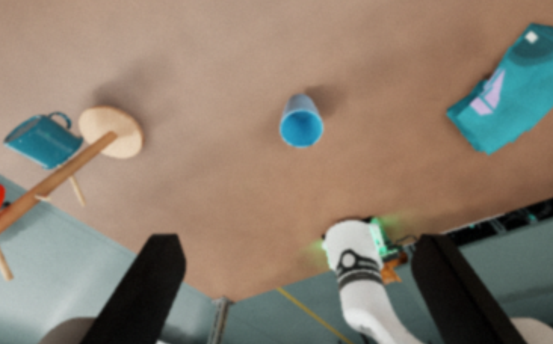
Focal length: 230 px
1. Looking at this photo, is the blue mug at (35, 139) or the wooden mug tree at (101, 130) farther from where the picture was taken? Return JSON.
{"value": "wooden mug tree"}
2. Looking at this photo, is the surface at (144, 58) or the surface at (162, 198) farther from where the picture was taken? Return JSON.
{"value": "surface at (162, 198)"}
3. Looking at this photo, is the surface at (281, 35) or the surface at (148, 148) farther from where the picture was taken? Return JSON.
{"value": "surface at (148, 148)"}
4. Looking at this photo, is the surface at (386, 281) or the surface at (53, 26) farther from where the picture was taken? Return JSON.
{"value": "surface at (386, 281)"}
